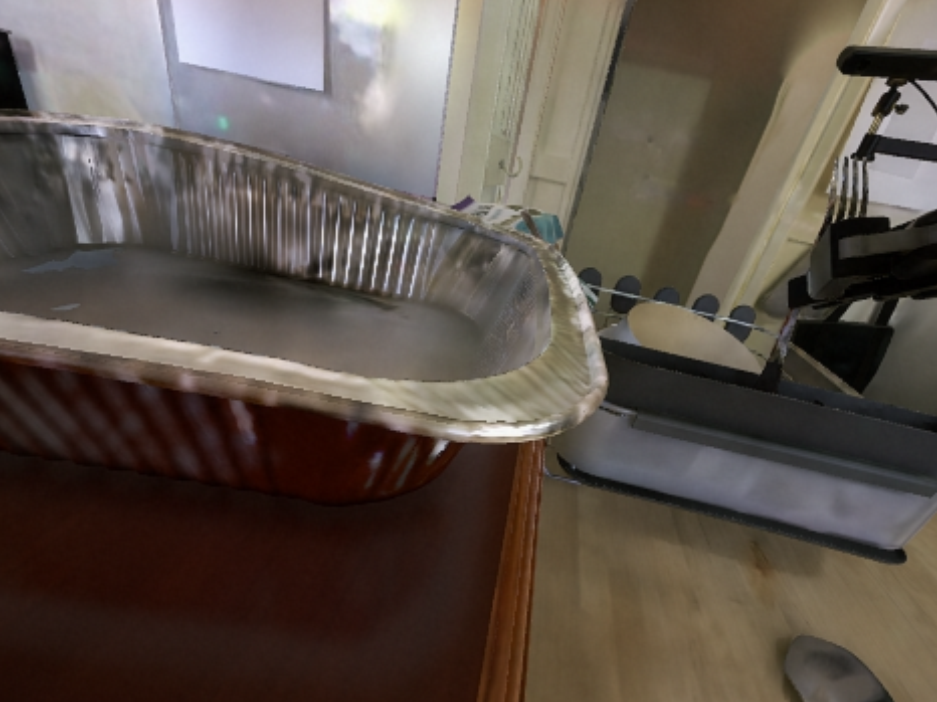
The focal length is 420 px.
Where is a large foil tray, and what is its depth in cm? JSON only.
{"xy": [107, 244], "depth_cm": 27.1}
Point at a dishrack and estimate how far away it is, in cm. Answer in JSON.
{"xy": [604, 433], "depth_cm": 32.3}
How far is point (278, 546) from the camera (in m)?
0.118
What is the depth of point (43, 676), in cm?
8.3
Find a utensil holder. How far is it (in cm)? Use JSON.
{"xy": [728, 399], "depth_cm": 29.9}
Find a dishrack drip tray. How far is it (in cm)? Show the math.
Pixel: (805, 536)
Edge pixels: (561, 466), (904, 561)
Apparent span = √((904 − 561)² + (561 − 466)²) = 356 px
Real span ≈ 28.4 cm
Depth = focal length × real span / apparent span = 420 × 28.4 / 356 = 33.5 cm
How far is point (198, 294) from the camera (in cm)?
23.9
